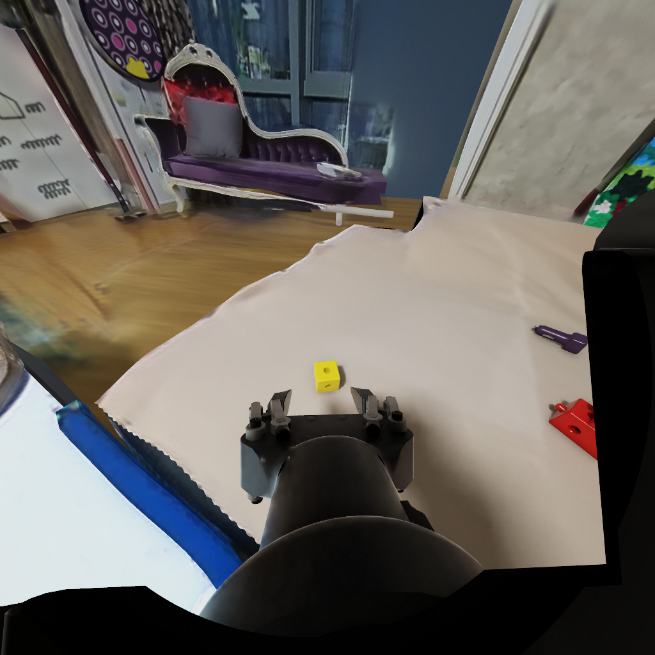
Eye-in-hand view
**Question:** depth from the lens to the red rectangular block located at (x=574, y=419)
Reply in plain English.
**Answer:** 9.8 in or so.

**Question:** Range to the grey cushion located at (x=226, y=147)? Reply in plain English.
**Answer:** It's roughly 59.2 in from the lens.

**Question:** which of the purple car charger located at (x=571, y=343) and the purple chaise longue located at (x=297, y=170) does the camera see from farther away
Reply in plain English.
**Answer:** The purple chaise longue is further.

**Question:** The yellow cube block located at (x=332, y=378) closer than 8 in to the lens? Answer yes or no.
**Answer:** No

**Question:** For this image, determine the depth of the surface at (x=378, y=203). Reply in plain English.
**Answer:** Around 53.5 in.

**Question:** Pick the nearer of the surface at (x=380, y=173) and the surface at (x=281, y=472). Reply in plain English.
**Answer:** It's the surface at (x=281, y=472).

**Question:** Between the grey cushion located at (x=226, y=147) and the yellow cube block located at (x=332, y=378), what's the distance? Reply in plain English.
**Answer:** The distance is about 77.1 in.

